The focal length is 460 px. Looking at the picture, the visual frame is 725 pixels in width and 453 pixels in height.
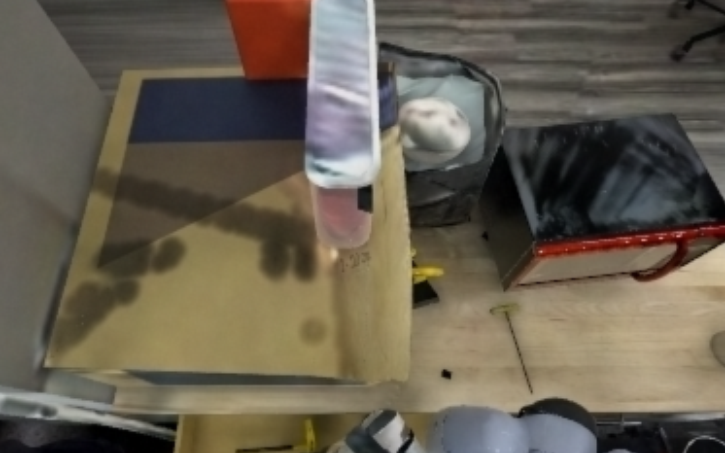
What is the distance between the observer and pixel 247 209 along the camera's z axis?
1012mm

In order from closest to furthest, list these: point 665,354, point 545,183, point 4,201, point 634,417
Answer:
point 4,201 → point 545,183 → point 665,354 → point 634,417

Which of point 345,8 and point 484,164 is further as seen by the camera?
point 484,164

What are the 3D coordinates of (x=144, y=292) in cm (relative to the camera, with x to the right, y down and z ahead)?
(-44.2, 13.1, 92.9)

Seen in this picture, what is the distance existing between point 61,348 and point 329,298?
1.720ft

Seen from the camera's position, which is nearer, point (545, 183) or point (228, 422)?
point (545, 183)

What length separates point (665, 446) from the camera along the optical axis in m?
1.096

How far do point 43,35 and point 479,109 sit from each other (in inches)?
40.06

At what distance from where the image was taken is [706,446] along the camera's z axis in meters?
1.140

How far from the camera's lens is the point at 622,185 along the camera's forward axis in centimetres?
112.2

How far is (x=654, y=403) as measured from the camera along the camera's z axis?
1.190 meters

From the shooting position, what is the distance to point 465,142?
3.865 feet

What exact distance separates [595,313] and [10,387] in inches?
52.66

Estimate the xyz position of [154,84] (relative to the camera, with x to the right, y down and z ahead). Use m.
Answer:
(-0.532, -0.365, 1.156)

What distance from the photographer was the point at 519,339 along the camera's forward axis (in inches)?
49.01

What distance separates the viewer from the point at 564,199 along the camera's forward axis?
1.102 m

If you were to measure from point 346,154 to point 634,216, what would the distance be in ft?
2.415
